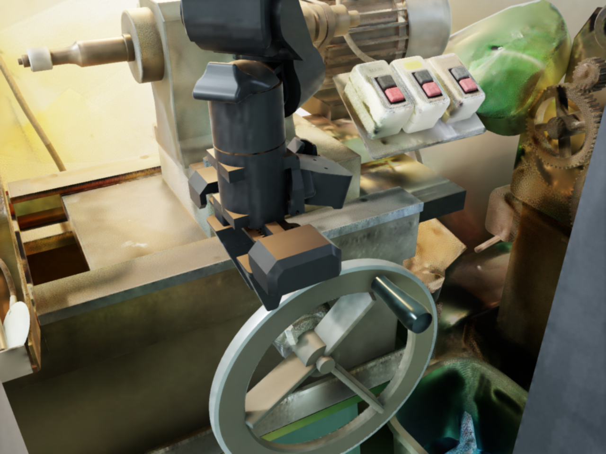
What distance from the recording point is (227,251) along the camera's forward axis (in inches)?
20.75

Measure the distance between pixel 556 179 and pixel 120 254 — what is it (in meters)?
0.92

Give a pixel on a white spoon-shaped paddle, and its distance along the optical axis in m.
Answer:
(18, 309), 0.483 m

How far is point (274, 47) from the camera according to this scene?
1.363 ft

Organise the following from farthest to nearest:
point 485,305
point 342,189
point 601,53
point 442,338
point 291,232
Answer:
point 485,305 > point 442,338 > point 601,53 > point 342,189 > point 291,232

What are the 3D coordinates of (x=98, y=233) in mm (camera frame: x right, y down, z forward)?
(-236, 8, 681)

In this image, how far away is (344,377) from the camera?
66.9cm

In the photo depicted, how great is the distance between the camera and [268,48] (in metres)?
0.41

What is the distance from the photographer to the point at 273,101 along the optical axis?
429mm

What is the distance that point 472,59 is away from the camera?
115.5cm

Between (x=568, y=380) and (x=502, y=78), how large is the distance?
70.7 cm

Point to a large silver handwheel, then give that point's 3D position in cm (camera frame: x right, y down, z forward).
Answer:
(413,295), at (11.9, 7.4, 63.6)

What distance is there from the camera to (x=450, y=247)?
4.557 feet

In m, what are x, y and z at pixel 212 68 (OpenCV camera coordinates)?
(-0.062, -0.109, 0.404)

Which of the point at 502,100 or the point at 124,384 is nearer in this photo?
the point at 124,384

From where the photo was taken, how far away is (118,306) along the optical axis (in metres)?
0.57

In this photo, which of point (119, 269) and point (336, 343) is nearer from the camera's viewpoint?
point (119, 269)

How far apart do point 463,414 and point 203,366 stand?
29.17 inches

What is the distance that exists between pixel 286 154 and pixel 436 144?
1.092ft
